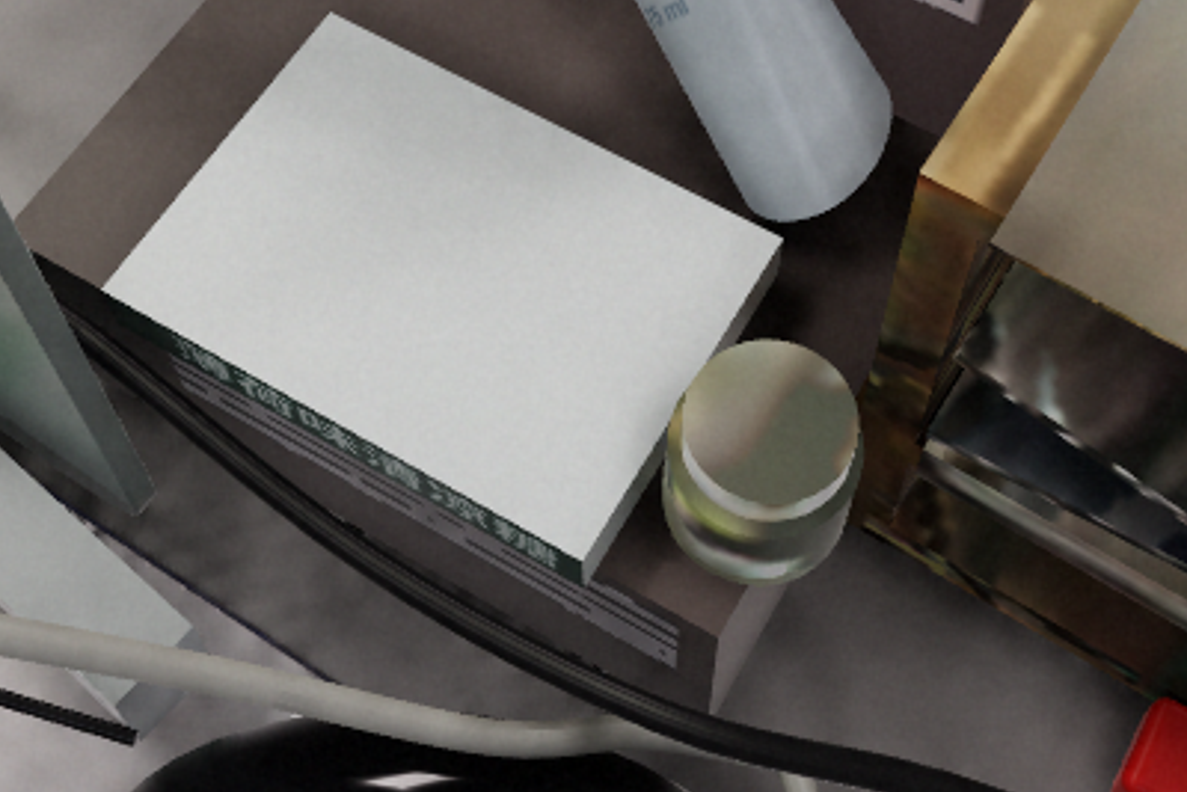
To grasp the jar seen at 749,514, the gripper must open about 3 centimeters.
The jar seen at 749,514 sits 31 centimeters from the camera.
